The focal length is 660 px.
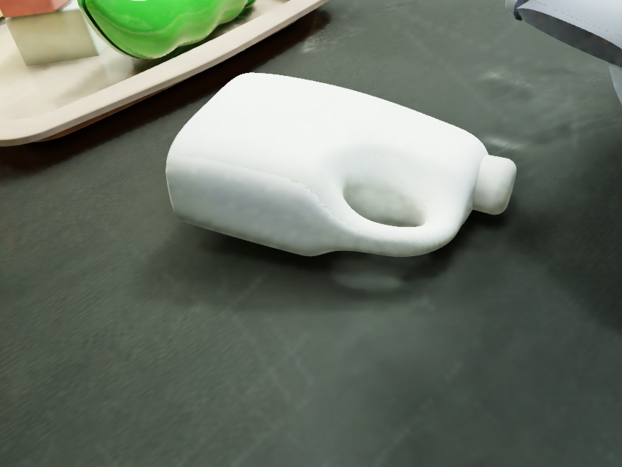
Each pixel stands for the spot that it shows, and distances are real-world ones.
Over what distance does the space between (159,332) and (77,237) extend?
0.050 m

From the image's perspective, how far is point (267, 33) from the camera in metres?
0.235

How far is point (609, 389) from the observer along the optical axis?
109 millimetres

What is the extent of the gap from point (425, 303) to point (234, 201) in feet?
0.146

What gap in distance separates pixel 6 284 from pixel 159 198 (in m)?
0.045

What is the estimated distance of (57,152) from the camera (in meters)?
0.216

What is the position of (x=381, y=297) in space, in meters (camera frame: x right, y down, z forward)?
(0.014, 0.013, 0.135)

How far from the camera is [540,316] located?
0.124 meters

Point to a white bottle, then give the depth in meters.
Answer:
[275, 151], 0.134 meters

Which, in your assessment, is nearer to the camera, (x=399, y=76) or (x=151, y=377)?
(x=151, y=377)

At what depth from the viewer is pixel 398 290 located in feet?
0.446

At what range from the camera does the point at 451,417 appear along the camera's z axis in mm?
110

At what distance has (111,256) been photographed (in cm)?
16.4

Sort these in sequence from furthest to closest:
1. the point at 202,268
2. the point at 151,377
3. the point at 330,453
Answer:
the point at 202,268 → the point at 151,377 → the point at 330,453

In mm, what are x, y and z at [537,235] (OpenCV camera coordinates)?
(48, 0, 142)

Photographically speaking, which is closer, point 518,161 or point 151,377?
point 151,377

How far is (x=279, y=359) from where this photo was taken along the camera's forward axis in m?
0.127

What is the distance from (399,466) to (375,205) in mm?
56
